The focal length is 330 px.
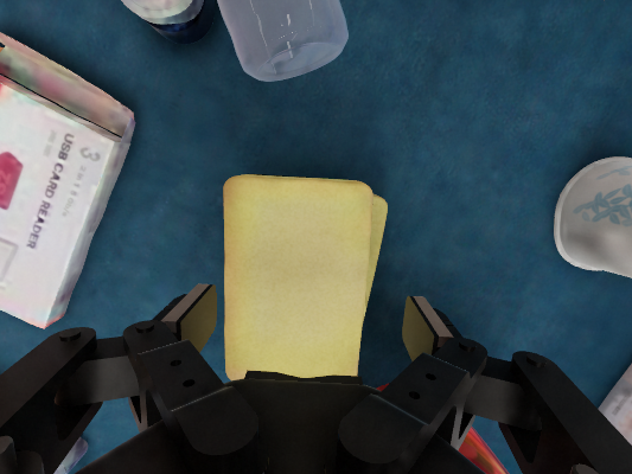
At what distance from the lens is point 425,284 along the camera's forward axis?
225mm

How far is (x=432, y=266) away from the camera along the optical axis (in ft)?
0.73

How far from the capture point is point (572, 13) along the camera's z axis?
187 millimetres

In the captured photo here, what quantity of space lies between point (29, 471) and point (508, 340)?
0.26 m

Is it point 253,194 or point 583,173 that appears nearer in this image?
point 253,194

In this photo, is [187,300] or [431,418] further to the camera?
[187,300]

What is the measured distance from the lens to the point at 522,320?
0.23 m

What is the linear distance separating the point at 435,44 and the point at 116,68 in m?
0.19

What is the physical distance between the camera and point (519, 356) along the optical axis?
0.10 m

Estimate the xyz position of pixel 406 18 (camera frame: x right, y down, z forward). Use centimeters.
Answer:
(5.2, -12.6, 18.9)

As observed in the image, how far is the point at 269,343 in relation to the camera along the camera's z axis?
17.4 cm

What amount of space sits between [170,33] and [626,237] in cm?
26.1

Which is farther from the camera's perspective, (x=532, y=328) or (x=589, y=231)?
(x=532, y=328)

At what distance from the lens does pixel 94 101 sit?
198 mm

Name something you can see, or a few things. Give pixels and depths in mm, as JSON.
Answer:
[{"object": "small jar", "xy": [185, 36], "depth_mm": 181}, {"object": "yellow sponge", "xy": [304, 306], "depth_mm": 169}]

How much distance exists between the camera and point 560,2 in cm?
18.6

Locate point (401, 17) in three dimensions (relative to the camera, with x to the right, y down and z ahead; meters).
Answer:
(0.049, -0.126, 0.188)

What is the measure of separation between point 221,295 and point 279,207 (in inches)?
3.96
